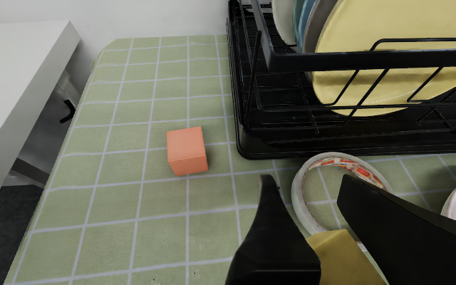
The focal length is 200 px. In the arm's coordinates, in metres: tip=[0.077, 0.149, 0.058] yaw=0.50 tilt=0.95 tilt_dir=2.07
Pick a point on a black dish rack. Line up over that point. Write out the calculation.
Black dish rack: pixel (298, 120)
Spot straight below the gripper: (274, 219)
Gap right in the image ≈ 0.040 m
Gap up in the image ≈ 0.109 m
Image right, in the arm's axes = (cos(yaw), sin(yaw)) = (cos(0.50), sin(0.50)) = (0.878, 0.479)
Image up, in the arm's axes = (-sin(yaw), cos(yaw)) = (-0.479, 0.878)
Move = gap right × image right + gap up × image up = 0.040 × (0.878, 0.479) + 0.109 × (-0.479, 0.878) = (-0.017, 0.115) m
New position = tip + move = (0.077, 0.149) + (-0.017, 0.115) = (0.060, 0.264) m
Distance to move = √((-0.017)² + 0.115²) = 0.116 m
Lined up before moving (within 0.02 m)? 0.116 ≥ 0.02, so no
